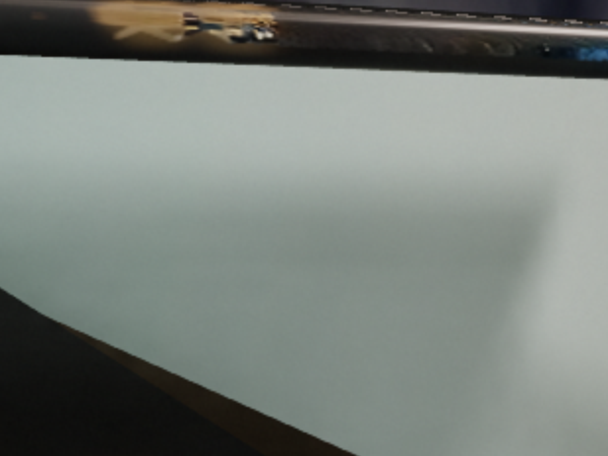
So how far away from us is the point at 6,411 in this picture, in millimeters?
688 mm.
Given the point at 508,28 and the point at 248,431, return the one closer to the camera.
The point at 508,28.
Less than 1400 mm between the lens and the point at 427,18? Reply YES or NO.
YES.
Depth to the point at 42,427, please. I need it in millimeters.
673 mm.
